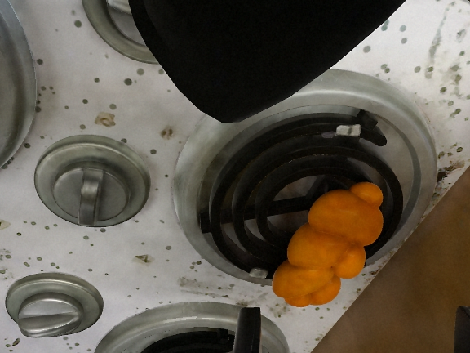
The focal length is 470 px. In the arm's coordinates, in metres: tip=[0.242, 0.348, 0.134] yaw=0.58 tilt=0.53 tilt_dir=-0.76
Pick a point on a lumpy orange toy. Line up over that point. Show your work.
Lumpy orange toy: pixel (339, 251)
Spot straight below the gripper: (303, 172)
Error right in the image ≈ 0.010 m
Error up in the image ≈ -0.022 m
Image right, in the arm's axes = (cos(yaw), sin(yaw)) = (cos(0.58), sin(0.58)) = (0.836, 0.548)
Image up, in the arm's axes = (-sin(yaw), cos(yaw)) = (-0.548, 0.836)
Move = error right × image right + error up × image up = 0.010 × (0.836, 0.548) + (-0.022) × (-0.548, 0.836) = (0.020, -0.013) m
Goal = tip + move = (0.242, 0.348) + (0.020, -0.013) = (0.262, 0.335) m
Distance to move = √(0.020² + (-0.013)²) = 0.024 m
Lined up to begin with (within 0.02 m)? 0.024 ≥ 0.02, so no
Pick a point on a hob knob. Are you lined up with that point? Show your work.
Hob knob: pixel (94, 180)
Spot straight below the gripper: (303, 172)
Error right in the image ≈ -0.096 m
Error up in the image ≈ 0.015 m
Image right, in the arm's axes = (cos(yaw), sin(yaw)) = (cos(0.58), sin(0.58)) = (0.836, 0.548)
Image up, in the arm's axes = (-sin(yaw), cos(yaw)) = (-0.548, 0.836)
Move = error right × image right + error up × image up = -0.096 × (0.836, 0.548) + 0.015 × (-0.548, 0.836) = (-0.088, -0.040) m
Goal = tip + move = (0.242, 0.348) + (-0.088, -0.040) = (0.154, 0.308) m
Distance to move = √((-0.088)² + (-0.040)²) = 0.097 m
Lined up (within 0.02 m)? 0.097 ≥ 0.02, so no
